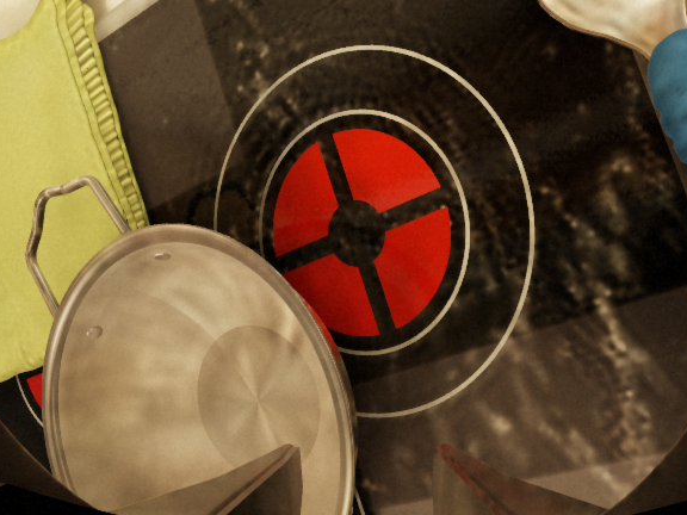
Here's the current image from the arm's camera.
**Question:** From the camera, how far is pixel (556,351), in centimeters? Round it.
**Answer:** 16cm

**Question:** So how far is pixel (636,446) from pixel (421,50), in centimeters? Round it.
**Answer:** 10cm

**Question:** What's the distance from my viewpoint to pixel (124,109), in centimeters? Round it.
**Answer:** 22cm

